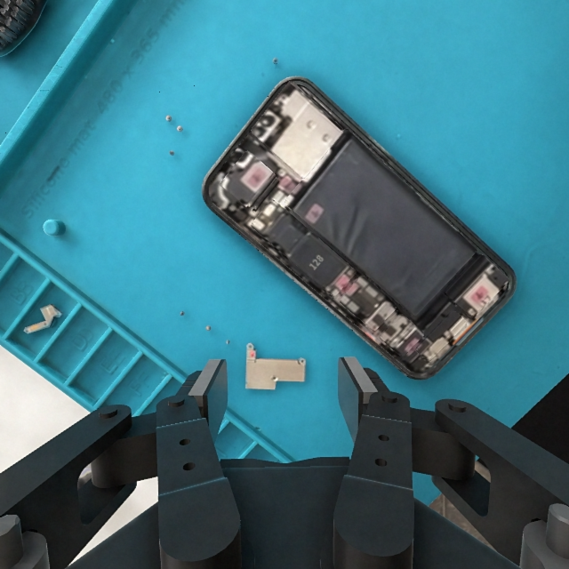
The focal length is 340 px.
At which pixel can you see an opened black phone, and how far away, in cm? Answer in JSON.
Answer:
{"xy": [325, 190], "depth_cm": 16.0}

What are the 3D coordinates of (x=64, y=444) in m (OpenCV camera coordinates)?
(-0.055, 0.040, 0.086)

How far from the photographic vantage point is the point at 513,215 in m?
0.168

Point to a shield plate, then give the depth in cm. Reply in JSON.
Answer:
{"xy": [276, 372], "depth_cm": 18.0}

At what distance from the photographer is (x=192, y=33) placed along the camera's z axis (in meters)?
0.156

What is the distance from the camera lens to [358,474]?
6.7cm

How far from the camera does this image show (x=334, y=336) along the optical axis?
0.586 feet

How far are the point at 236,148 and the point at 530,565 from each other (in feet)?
0.536

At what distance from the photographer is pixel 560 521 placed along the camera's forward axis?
0.204 ft

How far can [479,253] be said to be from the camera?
166 millimetres

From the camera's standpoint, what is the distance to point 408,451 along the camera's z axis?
0.074 meters

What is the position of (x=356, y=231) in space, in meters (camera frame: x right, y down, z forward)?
(0.034, -0.025, 0.163)

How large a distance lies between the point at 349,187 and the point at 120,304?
128 millimetres

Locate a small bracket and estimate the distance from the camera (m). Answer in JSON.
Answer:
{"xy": [51, 315], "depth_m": 0.175}

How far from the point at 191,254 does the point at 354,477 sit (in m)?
0.134

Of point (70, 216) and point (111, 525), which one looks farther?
point (111, 525)

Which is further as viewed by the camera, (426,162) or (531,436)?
(531,436)

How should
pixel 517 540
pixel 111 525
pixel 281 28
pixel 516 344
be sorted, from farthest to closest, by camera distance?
pixel 111 525
pixel 516 344
pixel 281 28
pixel 517 540

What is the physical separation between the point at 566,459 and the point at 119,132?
74.7cm

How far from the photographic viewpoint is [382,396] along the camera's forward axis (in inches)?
4.20
